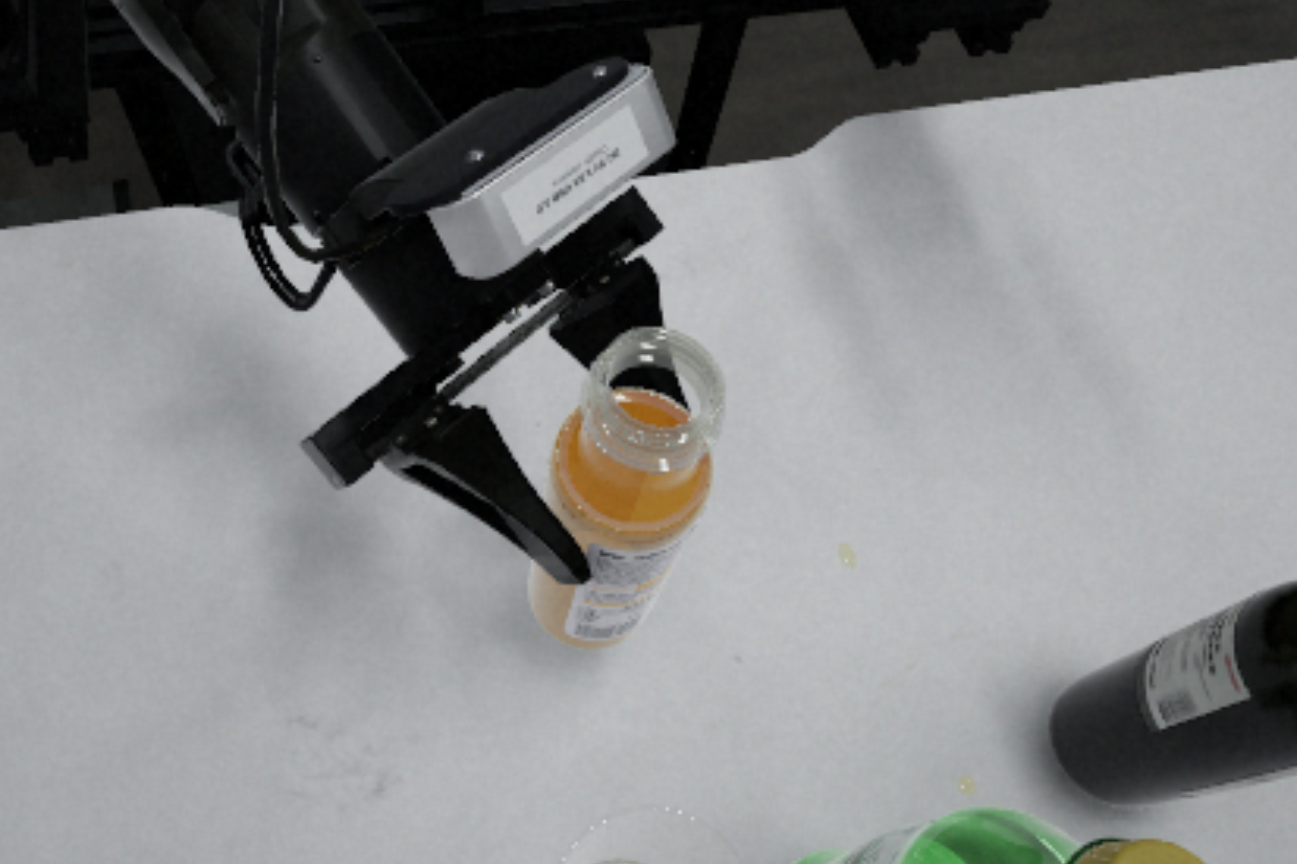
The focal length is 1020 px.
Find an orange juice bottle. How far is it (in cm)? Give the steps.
Position in the image: (673, 397)
Edges: (550, 451), (696, 525)
Size in pixels = sqrt((696 - 550)^2 + (525 - 451)^2) = 164 px
Physical size ≈ 5.2 cm
Distance = focal length * physical size / size in pixels = 1020 * 5.2 / 164 = 32.3 cm
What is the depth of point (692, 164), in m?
1.110
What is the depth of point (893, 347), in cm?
57.4
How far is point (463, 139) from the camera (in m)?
0.278
